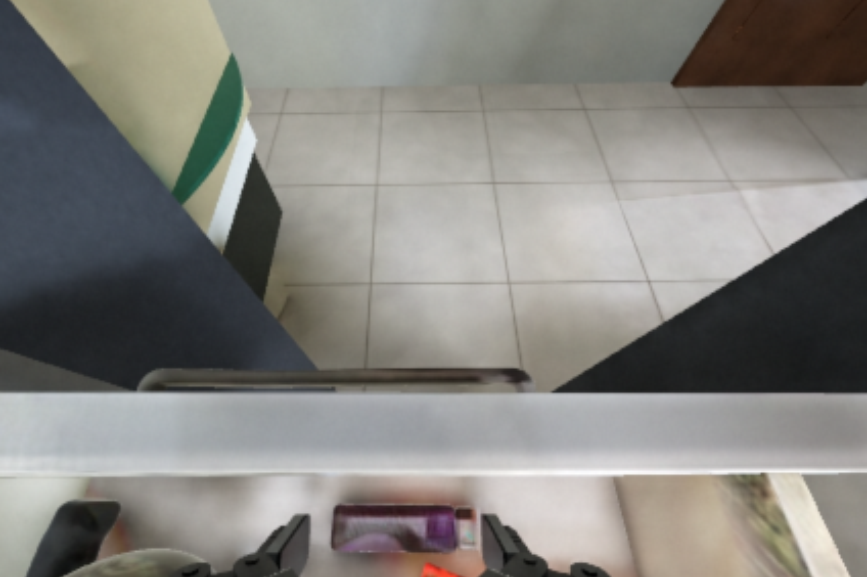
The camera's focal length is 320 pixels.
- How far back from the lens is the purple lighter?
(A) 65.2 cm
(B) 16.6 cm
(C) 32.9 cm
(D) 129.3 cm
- B
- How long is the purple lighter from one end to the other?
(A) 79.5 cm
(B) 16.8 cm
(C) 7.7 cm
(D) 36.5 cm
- C
